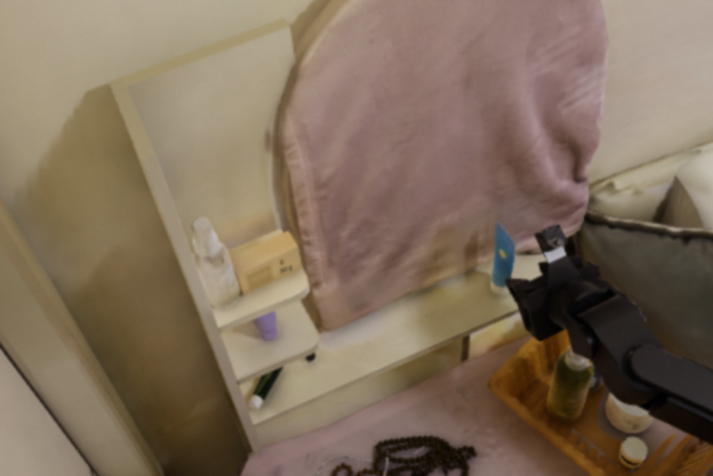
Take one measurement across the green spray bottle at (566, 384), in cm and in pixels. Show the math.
Actual size ~ 4.6 cm
Edge pixels: (551, 380), (586, 391)
Size in pixels = sqrt((586 - 551)**2 + (391 - 380)**2) = 37 px
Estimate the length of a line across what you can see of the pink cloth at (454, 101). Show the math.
Actual size ~ 41.4 cm
Edge pixels: (280, 171), (607, 40)
Size in pixels = sqrt((607 - 280)**2 + (171 - 40)**2) = 352 px
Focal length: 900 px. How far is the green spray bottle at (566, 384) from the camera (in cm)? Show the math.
Depth = focal length * actual size / size in pixels = 900 * 4.6 / 37 = 111.9 cm
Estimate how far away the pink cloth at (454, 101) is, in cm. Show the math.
Depth = focal length * actual size / size in pixels = 900 * 41.4 / 352 = 105.9 cm
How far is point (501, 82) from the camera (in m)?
1.02
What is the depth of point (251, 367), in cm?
110.6
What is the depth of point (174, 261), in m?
1.11
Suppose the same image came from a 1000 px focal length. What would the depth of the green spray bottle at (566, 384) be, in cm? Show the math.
Depth = focal length * actual size / size in pixels = 1000 * 4.6 / 37 = 124.3 cm
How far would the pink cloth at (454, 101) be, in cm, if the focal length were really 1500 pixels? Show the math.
Depth = focal length * actual size / size in pixels = 1500 * 41.4 / 352 = 176.4 cm
